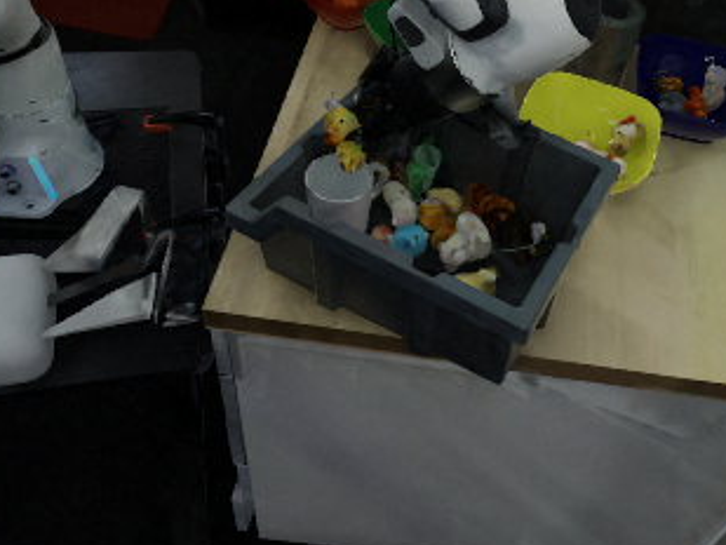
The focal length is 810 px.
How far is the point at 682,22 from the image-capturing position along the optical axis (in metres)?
1.22

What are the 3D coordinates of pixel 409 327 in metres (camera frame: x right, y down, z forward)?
(0.057, 0.058, 0.909)

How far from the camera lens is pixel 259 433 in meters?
1.28

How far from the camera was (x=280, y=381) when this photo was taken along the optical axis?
1.15m

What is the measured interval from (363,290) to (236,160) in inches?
58.17

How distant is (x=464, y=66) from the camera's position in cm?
72.6

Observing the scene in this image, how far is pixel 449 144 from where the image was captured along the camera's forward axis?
3.333 ft

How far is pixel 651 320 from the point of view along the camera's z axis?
0.98 meters

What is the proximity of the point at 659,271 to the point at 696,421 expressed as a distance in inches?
8.57

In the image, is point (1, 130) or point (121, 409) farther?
point (121, 409)

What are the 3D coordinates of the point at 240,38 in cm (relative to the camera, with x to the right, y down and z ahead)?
(-37.4, -75.4, 264.2)

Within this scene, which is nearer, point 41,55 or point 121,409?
point 41,55

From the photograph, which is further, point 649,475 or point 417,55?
point 649,475

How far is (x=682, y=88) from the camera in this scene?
1239 mm

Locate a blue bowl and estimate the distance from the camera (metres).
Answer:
(668,55), 1.225 metres

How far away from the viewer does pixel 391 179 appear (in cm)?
105.3

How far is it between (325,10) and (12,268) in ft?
1.80

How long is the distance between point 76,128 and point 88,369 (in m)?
0.31
